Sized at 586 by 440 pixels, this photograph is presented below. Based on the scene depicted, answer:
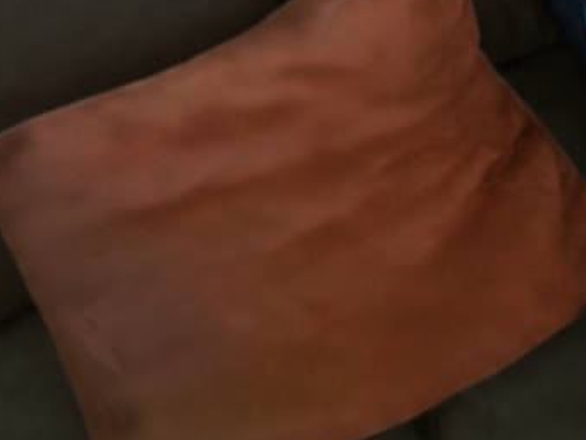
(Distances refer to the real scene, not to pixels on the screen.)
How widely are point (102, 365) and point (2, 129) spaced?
172 mm

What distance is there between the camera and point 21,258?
1850mm

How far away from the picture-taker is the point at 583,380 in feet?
6.69

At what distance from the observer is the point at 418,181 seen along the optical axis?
6.225ft

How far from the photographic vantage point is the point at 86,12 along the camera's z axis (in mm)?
1863

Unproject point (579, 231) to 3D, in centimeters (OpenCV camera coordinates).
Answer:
(19.7, 0.8, 193.5)

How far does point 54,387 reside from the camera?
203.5 cm

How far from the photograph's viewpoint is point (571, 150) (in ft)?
6.83

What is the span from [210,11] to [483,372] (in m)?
0.31

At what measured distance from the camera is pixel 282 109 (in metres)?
1.86

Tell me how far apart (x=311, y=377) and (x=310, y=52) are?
22.1 cm

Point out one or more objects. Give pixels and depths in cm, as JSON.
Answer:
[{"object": "orange pillow", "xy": [329, 232], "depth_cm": 187.6}]

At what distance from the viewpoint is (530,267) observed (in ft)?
6.31

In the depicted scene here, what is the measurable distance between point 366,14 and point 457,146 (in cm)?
11.0

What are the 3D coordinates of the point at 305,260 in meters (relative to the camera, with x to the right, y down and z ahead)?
(0.008, 0.027, 1.876)
